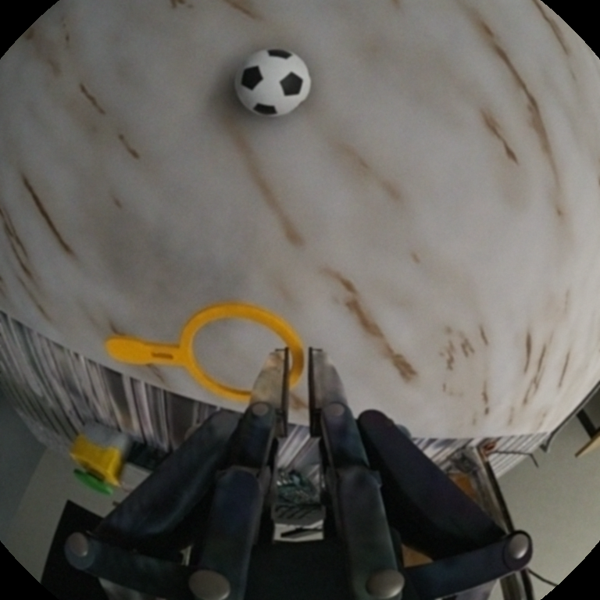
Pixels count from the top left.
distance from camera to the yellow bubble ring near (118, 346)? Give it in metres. 0.119 metres.
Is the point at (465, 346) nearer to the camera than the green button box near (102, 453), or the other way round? The point at (465, 346).
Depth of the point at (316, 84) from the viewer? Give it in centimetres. 10.5 centimetres.
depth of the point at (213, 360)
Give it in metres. 0.198 metres.
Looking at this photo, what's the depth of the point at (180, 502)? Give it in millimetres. 51 millimetres.
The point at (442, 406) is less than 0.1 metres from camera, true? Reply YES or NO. NO.
